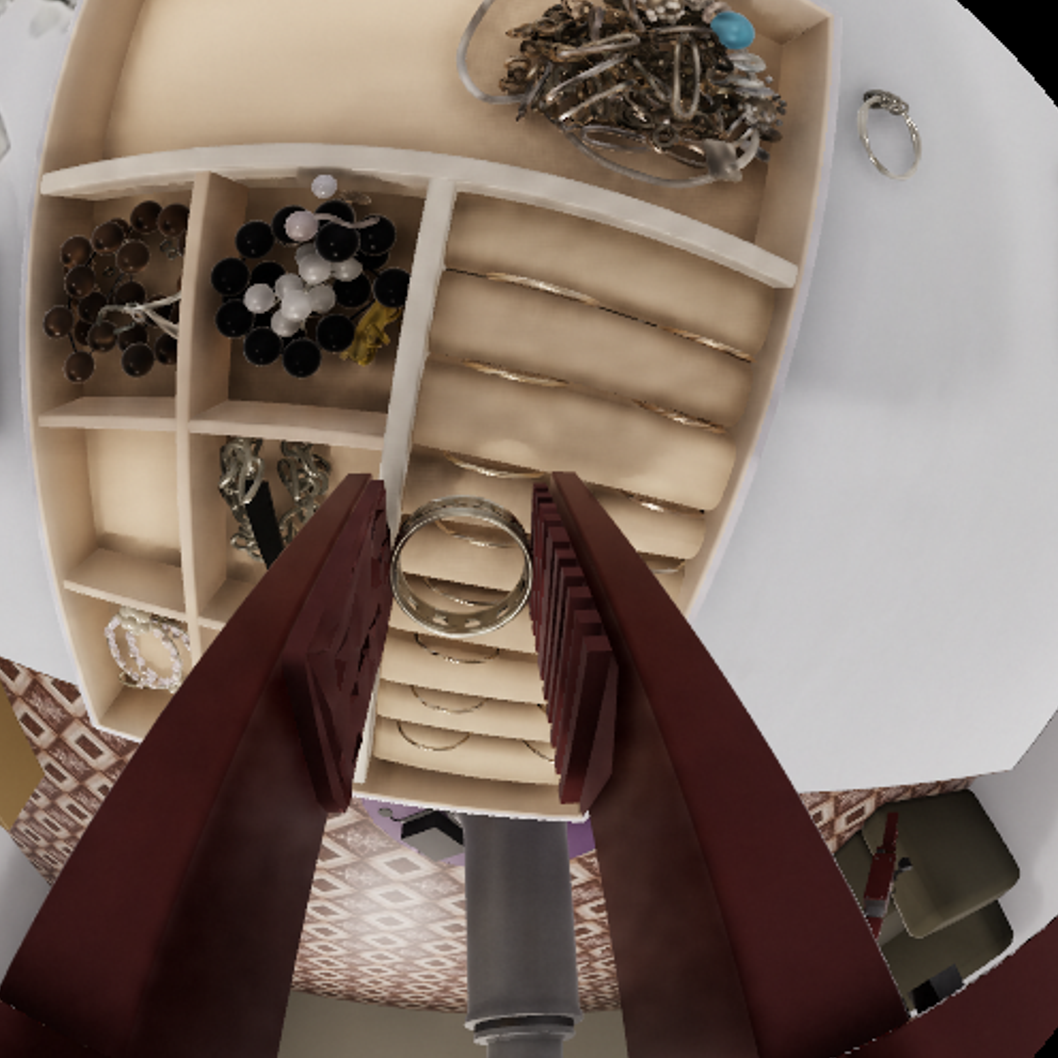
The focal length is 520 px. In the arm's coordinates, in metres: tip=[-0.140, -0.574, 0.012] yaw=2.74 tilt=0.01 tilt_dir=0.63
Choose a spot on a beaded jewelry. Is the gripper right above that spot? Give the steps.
Beaded jewelry: pixel (308, 295)
Spot straight below the gripper: (463, 499)
Offset right in the picture: about -0.026 m
Offset up in the picture: about 0.039 m
Picture right, in the arm's axes = (cos(yaw), sin(yaw)) = (cos(2.74), sin(2.74)) = (-0.920, 0.391)
Picture up, in the arm's axes = (-sin(yaw), cos(yaw)) = (-0.391, -0.920)
Move = offset right * picture right + offset up * picture up = -0.026 * (-0.920, 0.391) + 0.039 * (-0.391, -0.920) = (0.009, -0.046) m
Target = tip + move = (-0.140, -0.574) + (0.009, -0.046) = (-0.131, -0.620) m
Distance to move = sqrt(0.009^2 + (-0.046)^2) = 0.047 m
Lined up (within 0.02 m)? 0.047 >= 0.02, so no
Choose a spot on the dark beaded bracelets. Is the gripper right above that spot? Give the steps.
Dark beaded bracelets: pixel (131, 291)
Spot straight below the gripper: (463, 499)
Offset right in the picture: about -0.069 m
Offset up in the picture: about 0.048 m
Picture right, in the arm's axes = (cos(yaw), sin(yaw)) = (cos(2.74), sin(2.74)) = (-0.920, 0.391)
Picture up, in the arm's axes = (-sin(yaw), cos(yaw)) = (-0.391, -0.920)
Move = offset right * picture right + offset up * picture up = -0.069 * (-0.920, 0.391) + 0.048 * (-0.391, -0.920) = (0.045, -0.071) m
Target = tip + move = (-0.140, -0.574) + (0.045, -0.071) = (-0.095, -0.645) m
Distance to move = sqrt(0.045^2 + (-0.071)^2) = 0.084 m
Lined up (within 0.02 m)? 0.084 >= 0.02, so no
